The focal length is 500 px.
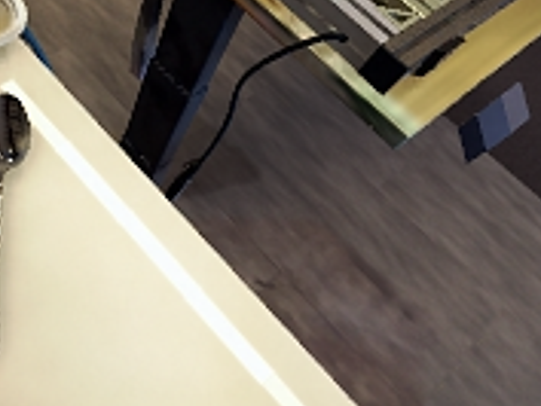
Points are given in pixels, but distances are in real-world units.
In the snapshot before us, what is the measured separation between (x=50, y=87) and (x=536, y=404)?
158.5 centimetres

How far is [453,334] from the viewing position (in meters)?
1.57

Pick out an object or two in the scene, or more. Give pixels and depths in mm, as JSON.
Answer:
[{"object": "silver spoon", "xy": [7, 129], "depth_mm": 293}]

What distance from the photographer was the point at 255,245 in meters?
1.43

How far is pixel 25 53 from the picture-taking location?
0.34 meters

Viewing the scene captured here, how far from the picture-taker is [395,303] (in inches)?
60.63

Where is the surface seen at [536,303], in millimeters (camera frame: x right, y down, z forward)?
(666, 306, 1759)

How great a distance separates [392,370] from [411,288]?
25.6 cm

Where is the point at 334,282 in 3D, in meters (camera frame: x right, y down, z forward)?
(0.139, 0.222, 1.486)

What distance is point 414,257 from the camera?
5.419 feet

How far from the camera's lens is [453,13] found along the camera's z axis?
736 millimetres

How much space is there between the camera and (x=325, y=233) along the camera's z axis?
1.56 metres

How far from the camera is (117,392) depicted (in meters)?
0.25

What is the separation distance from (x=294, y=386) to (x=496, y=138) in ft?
1.62
